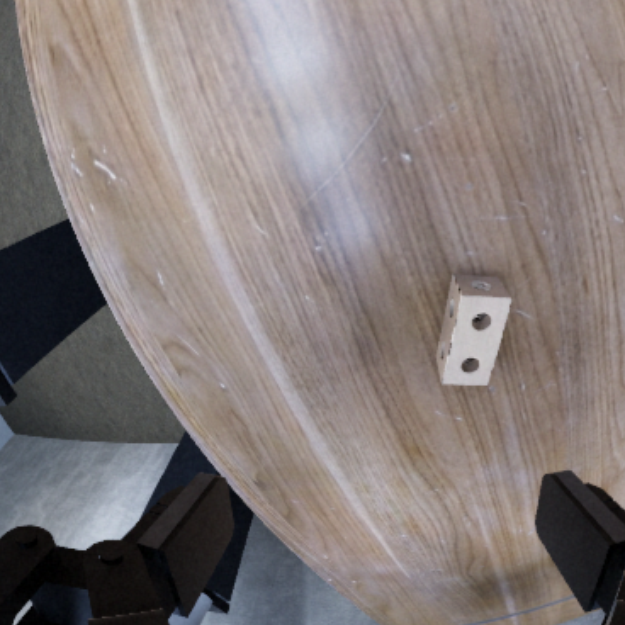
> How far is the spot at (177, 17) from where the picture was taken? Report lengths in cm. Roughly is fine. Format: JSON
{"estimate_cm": 18}
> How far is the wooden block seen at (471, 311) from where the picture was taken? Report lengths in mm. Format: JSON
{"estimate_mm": 204}
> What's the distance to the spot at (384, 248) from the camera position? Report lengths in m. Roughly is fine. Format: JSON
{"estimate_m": 0.22}
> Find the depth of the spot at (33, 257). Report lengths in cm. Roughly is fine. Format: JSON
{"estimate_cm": 44}
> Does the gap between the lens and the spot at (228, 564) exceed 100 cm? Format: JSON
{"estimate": false}
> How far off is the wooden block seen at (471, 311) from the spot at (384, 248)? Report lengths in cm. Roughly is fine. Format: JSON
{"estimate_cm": 6}
